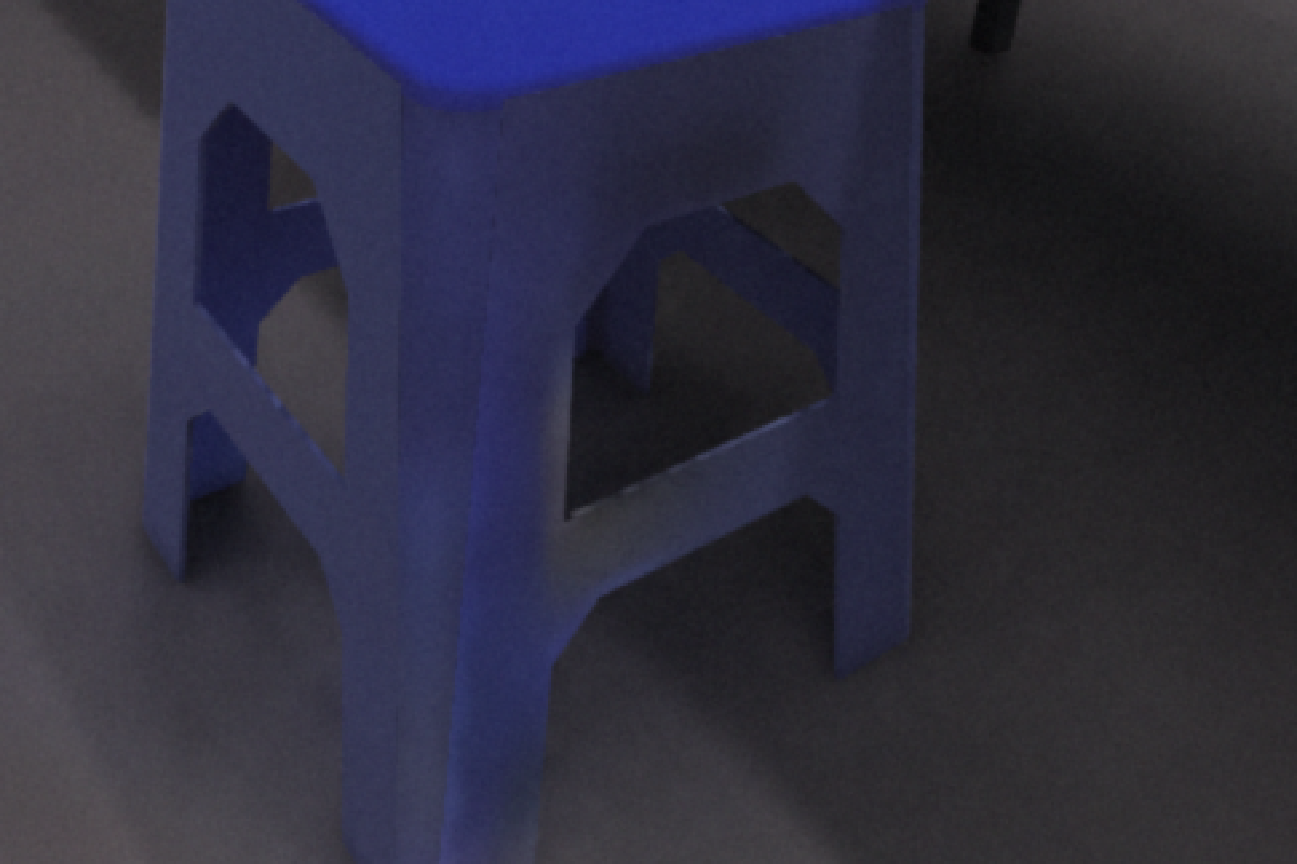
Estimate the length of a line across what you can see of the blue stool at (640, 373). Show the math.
Physical size: about 46.4 cm
Opposite edges: (149, 360), (914, 381)
Apparent size = sqrt((914 - 149)^2 + (381 - 360)^2) = 765 px
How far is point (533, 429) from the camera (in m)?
0.64
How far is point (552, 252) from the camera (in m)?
0.61
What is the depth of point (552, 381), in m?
0.64
